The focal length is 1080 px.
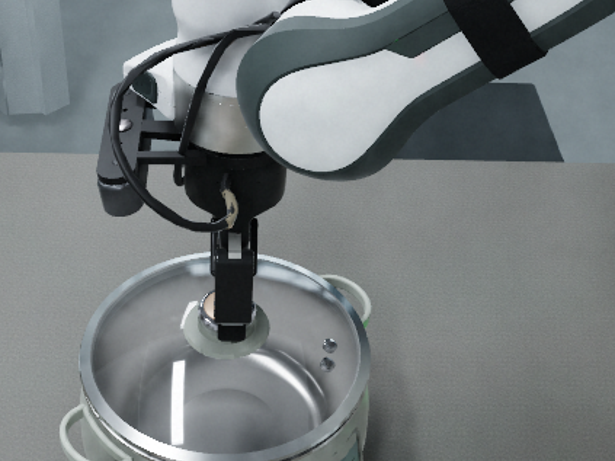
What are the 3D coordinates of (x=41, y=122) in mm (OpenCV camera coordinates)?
(-658, -266, 2664)

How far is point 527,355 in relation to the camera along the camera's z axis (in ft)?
3.72

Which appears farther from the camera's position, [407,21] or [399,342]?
[399,342]

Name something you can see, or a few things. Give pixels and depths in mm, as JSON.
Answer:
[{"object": "clear glass pot lid", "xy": [294, 359], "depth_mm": 889}]

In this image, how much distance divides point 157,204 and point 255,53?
11.4 centimetres

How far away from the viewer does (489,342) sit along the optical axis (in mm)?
1144

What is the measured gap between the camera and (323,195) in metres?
1.32

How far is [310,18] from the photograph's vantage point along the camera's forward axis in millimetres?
580

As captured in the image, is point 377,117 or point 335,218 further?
point 335,218

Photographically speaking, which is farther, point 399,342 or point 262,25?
point 399,342

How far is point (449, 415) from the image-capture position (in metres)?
1.07

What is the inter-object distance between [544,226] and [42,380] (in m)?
0.61

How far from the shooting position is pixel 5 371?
1078 mm

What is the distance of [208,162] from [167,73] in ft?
0.22

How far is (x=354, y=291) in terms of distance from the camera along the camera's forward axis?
101.2 centimetres

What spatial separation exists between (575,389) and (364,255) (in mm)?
282

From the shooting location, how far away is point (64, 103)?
8.642 feet

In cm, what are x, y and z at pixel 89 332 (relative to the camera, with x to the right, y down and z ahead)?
(-18.6, 8.7, 92.3)
